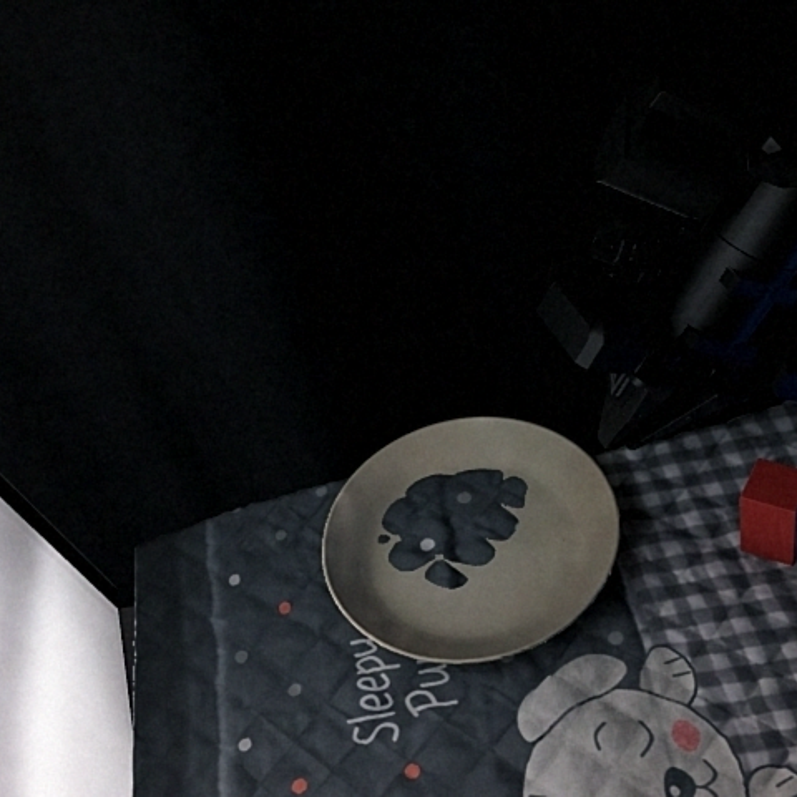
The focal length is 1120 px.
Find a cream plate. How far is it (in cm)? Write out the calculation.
Location: (498, 603)
Edge pixels: (322, 540), (619, 540)
Size in pixels = 619 - 322 = 297 px
Real size: about 19.7 cm
Depth = focal length * real size / size in pixels = 1120 * 19.7 / 297 = 74.3 cm
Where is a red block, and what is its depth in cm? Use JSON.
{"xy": [786, 517], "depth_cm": 65.3}
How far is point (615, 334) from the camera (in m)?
0.625
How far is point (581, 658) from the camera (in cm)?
68.6
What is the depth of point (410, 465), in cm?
81.4
